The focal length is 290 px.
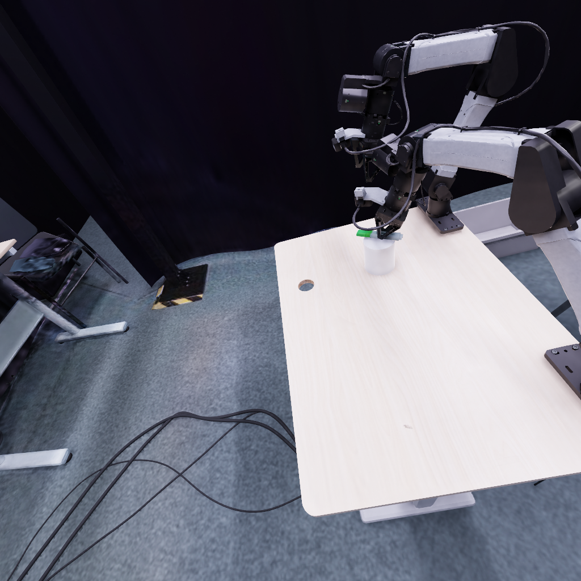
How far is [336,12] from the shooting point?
50.70 inches

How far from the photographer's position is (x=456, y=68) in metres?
1.468

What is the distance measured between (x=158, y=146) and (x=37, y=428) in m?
1.606

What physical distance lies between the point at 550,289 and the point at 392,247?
1110 millimetres

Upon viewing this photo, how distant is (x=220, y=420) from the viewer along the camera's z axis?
4.207 ft

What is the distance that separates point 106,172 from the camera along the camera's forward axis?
4.958ft

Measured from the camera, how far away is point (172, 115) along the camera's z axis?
1546mm

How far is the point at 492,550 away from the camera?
84.4 centimetres

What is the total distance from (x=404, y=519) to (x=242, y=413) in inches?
27.46

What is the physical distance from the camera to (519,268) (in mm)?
1489

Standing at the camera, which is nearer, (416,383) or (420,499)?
(420,499)

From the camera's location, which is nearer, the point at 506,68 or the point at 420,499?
the point at 420,499

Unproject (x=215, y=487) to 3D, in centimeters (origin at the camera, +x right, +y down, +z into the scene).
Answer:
(-28.4, 74.7, 112.0)

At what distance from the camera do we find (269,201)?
6.114ft

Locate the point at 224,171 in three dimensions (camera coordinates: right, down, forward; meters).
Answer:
(-0.388, -0.698, 1.728)

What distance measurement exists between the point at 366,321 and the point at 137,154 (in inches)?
64.56

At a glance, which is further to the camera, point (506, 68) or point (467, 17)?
point (467, 17)
